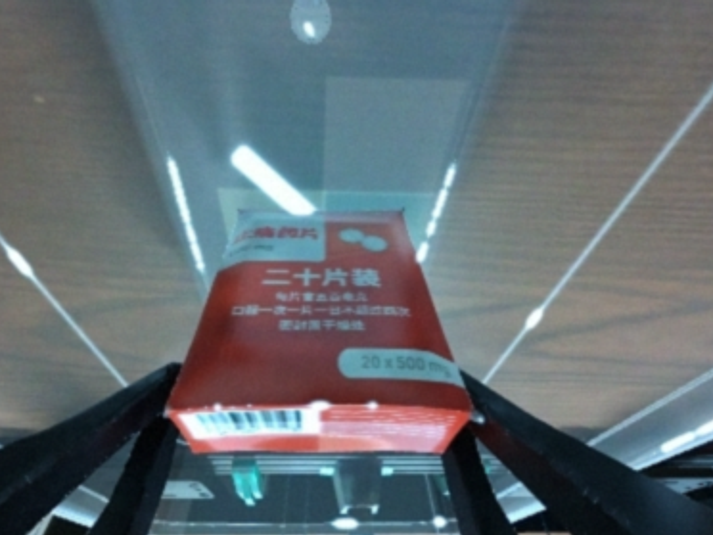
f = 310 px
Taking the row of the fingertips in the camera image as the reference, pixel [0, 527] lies below it.
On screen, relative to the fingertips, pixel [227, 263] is higher.
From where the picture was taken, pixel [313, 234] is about 10.7 cm away.
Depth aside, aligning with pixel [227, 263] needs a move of 2.7 cm to the left and 3.3 cm up.
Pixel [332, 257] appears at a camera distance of 9.8 cm.
